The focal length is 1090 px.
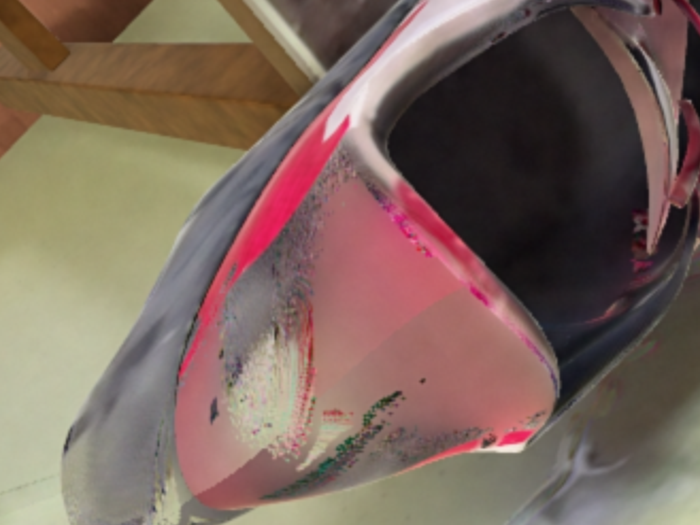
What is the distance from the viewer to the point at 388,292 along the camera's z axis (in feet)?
0.843

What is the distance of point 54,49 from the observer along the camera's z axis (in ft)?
2.594

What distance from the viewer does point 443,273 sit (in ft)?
0.807

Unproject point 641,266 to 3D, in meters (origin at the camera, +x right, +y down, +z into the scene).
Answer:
(0.095, 0.001, 0.350)

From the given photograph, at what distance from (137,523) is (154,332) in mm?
54

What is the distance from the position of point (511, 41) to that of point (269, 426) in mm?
157

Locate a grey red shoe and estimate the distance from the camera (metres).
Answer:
(552, 86), 0.371 metres

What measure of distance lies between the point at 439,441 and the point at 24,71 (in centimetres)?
65.9

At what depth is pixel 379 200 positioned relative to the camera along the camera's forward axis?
24.7 centimetres

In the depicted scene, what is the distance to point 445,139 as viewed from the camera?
34.7cm

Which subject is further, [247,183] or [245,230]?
[247,183]

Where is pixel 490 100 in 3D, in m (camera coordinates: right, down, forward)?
(0.046, -0.053, 0.356)

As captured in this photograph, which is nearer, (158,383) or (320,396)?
(320,396)

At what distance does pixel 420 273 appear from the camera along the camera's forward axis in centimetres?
25.0

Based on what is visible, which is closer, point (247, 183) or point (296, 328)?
point (296, 328)

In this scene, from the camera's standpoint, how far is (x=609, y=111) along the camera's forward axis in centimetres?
38.5

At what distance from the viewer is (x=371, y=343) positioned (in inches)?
10.48
